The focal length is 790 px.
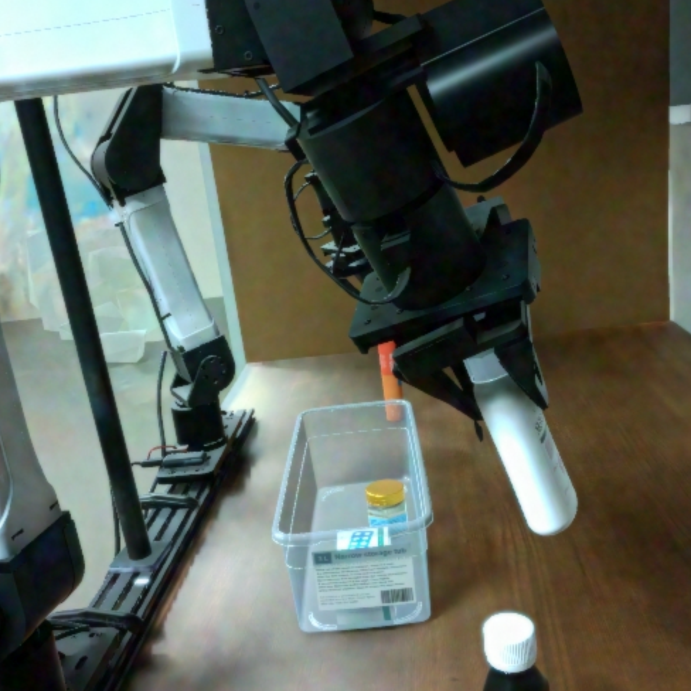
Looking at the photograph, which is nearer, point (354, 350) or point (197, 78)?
point (197, 78)

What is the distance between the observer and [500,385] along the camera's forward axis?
0.449 m

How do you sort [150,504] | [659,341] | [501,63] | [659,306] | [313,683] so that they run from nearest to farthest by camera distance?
[501,63], [313,683], [150,504], [659,341], [659,306]

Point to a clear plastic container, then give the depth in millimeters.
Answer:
[350, 449], 940 millimeters

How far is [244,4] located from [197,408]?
2.253 ft

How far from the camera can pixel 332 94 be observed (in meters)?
0.373

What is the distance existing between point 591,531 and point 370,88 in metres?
0.561

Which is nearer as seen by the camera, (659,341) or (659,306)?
(659,341)

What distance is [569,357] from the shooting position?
1.340 metres

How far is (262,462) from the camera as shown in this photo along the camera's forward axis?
105.9cm

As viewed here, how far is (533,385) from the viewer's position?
437 millimetres

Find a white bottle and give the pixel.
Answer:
(501, 415)

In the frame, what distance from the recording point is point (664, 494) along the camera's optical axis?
0.833 meters

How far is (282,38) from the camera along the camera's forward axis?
0.347m

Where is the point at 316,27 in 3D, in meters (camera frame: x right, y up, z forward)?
(-0.013, 0.138, 0.342)

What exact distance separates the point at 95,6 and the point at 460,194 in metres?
1.129

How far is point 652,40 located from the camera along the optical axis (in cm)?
134.7

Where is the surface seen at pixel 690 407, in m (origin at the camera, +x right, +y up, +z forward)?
(0.462, -0.083, 1.059)

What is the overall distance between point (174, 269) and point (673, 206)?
92.8 centimetres
